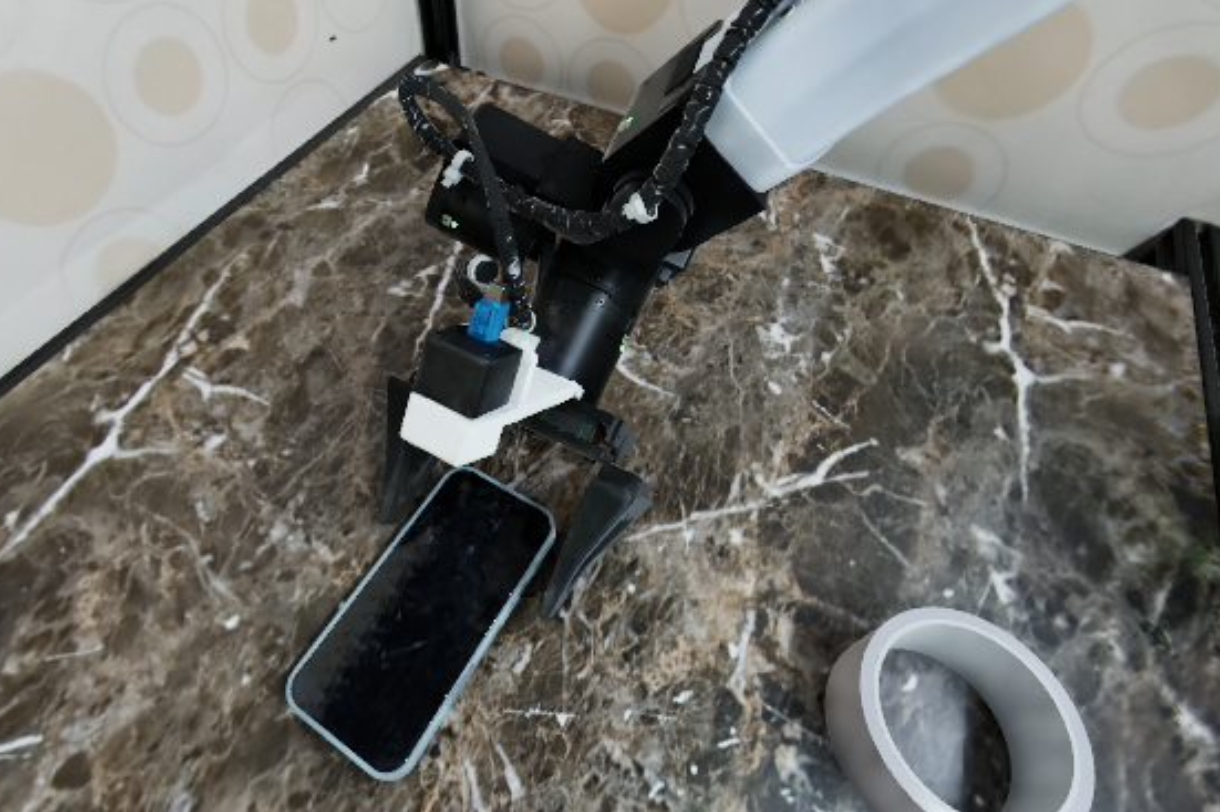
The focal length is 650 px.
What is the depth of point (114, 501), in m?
0.383
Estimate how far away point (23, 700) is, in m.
0.318
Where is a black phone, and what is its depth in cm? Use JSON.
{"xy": [435, 638], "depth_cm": 32.5}
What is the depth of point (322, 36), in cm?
62.0
